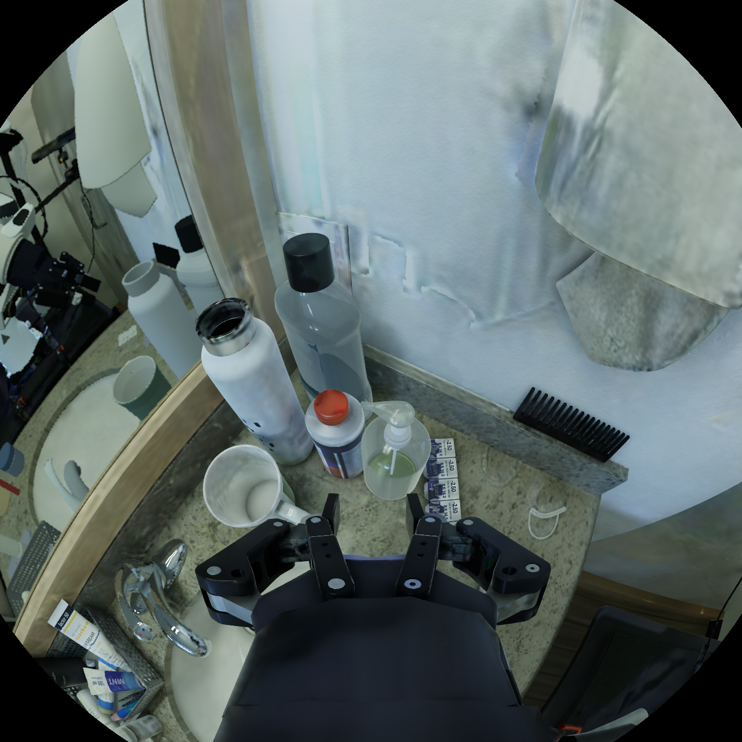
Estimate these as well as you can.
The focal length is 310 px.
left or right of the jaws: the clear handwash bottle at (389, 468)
right
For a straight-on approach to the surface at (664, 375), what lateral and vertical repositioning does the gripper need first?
28.2 cm right, 8.4 cm up
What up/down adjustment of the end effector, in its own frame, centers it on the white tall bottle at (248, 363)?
9.4 cm up
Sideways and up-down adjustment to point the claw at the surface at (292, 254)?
7.0 cm left, 18.9 cm up
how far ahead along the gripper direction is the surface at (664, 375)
1.3 cm
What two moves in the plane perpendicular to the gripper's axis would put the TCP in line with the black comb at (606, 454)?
30.1 cm right, 2.0 cm down
